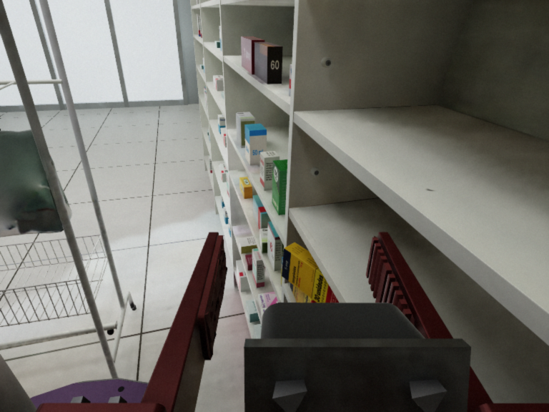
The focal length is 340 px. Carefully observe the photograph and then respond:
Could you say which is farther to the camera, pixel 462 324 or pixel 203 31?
pixel 203 31

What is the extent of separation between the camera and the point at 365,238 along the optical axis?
1.420ft

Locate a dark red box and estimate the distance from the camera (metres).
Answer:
(249, 61), 0.666 metres

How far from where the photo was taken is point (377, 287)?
5.17 inches

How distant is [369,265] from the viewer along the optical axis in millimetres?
142

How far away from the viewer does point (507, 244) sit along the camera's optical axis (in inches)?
7.11

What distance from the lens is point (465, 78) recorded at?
430mm

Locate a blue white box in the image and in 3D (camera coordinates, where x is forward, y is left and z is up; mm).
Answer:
(252,146), at (792, 51, 139)

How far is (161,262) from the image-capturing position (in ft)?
5.14

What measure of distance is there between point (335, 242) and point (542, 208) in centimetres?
23.2

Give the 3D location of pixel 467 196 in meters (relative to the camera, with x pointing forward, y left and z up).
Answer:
(0.230, -0.132, 0.007)

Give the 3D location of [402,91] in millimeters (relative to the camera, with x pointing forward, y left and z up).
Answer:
(454, -173, 154)

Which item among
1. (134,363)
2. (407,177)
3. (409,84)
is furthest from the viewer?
(134,363)

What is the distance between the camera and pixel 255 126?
2.617ft

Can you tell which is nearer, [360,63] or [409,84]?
[360,63]

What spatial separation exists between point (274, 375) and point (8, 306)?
1.68 meters

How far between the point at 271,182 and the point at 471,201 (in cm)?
49.0

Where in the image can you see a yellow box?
(246, 187)

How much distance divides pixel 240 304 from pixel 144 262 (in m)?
0.53

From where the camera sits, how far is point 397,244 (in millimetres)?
422
